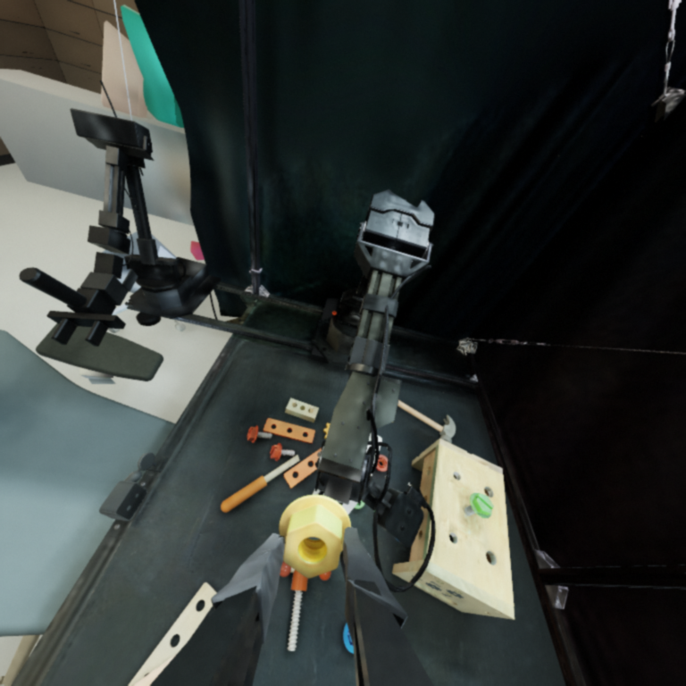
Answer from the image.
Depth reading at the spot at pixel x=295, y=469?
approx. 19.7 inches
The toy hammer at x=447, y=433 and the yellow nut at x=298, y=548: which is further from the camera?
the toy hammer
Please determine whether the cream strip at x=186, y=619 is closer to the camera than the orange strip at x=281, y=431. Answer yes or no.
yes
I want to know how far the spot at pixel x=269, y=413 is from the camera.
approx. 22.6 inches
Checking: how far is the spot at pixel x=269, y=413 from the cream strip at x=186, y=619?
approx. 12.6 inches
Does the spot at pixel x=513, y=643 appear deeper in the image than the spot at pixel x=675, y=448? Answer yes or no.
yes
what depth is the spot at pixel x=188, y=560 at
approx. 15.2 inches
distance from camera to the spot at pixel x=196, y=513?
approx. 16.8 inches
